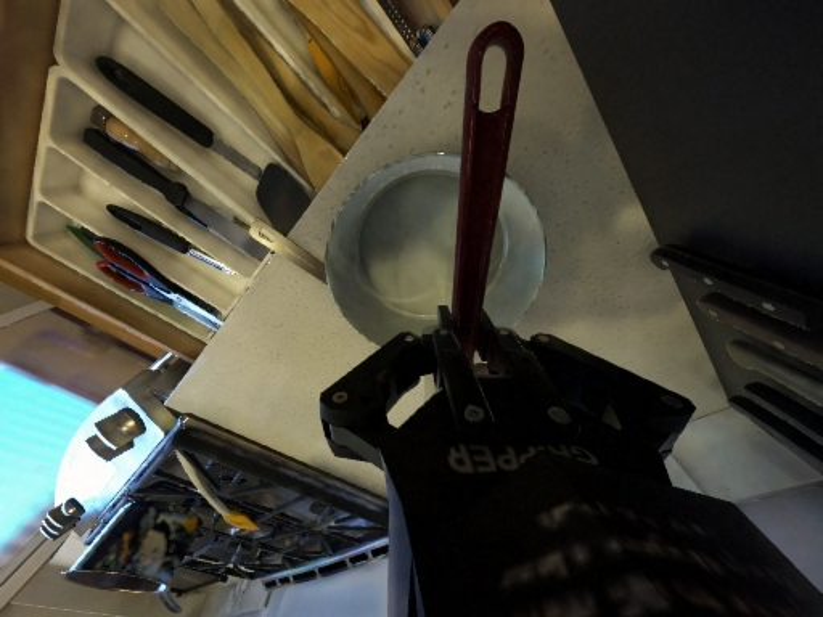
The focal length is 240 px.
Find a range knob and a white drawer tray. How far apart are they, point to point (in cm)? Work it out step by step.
Range knob: pixel (134, 426), depth ≈ 38.4 cm
White drawer tray: pixel (85, 196), depth ≈ 37.0 cm
Gap in the image plane ≈ 36.8 cm
Depth gap = 38.4 - 37.0 = 1.4 cm
Straight-line distance = √(gap in the image plane² + depth gap²) = √(36.8² + 1.4²) = 36.8 cm
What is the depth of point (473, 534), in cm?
3.9
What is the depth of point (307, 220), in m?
0.24
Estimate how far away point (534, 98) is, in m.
0.19
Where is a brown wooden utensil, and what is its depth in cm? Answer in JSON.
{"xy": [367, 106], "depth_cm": 27.1}
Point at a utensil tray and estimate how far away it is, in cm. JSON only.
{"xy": [140, 26], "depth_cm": 24.7}
